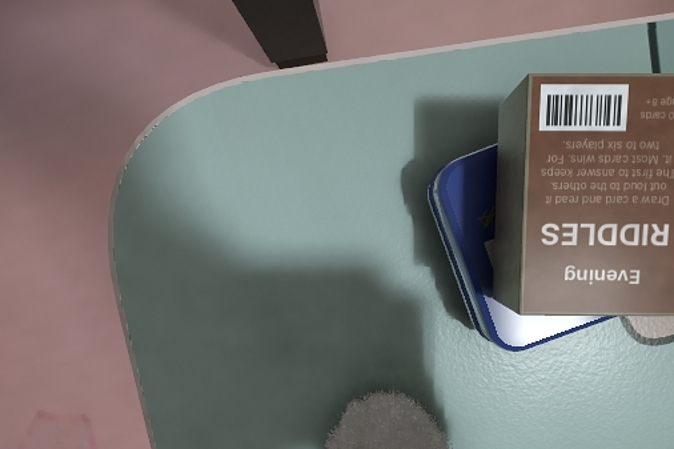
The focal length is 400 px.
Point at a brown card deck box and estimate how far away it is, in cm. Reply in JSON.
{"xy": [604, 183], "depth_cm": 9.3}
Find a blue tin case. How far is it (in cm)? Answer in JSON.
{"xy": [454, 263], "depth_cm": 13.3}
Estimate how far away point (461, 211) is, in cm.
11.8
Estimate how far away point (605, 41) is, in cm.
13.9
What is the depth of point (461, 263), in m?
0.122
